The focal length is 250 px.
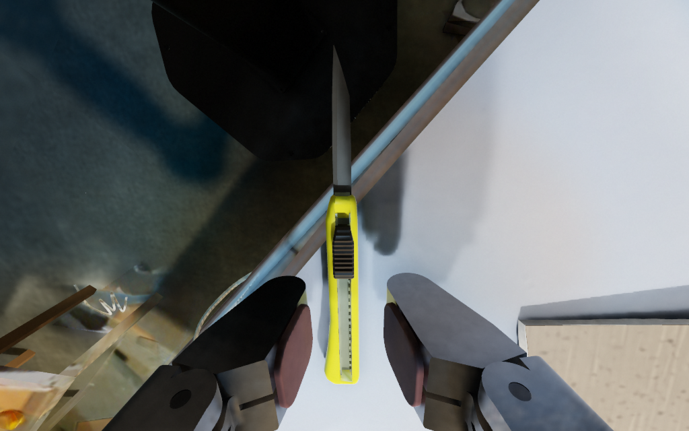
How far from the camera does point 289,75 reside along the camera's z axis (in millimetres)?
617

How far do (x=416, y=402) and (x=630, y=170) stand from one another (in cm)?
14.4

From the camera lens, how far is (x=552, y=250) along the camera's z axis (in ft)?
0.442

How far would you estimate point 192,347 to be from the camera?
8.4 centimetres

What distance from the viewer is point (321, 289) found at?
0.143 meters

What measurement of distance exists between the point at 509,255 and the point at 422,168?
0.226 feet

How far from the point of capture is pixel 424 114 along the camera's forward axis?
0.444 ft

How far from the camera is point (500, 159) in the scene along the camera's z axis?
11.9cm

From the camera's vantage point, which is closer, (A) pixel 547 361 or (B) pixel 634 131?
(B) pixel 634 131

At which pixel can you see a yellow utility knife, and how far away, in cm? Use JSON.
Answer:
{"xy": [346, 340], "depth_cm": 14.6}

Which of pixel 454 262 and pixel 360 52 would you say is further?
pixel 360 52

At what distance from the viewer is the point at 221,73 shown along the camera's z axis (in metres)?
0.630

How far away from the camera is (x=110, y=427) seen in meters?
0.061

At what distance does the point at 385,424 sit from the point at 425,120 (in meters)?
0.204

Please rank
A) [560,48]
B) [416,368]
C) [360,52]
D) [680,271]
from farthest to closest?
[360,52]
[680,271]
[560,48]
[416,368]

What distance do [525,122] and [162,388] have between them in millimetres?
164

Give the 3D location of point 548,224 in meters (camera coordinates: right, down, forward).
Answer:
(0.104, 0.005, 0.130)

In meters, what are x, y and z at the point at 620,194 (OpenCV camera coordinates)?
(0.135, -0.010, 0.124)
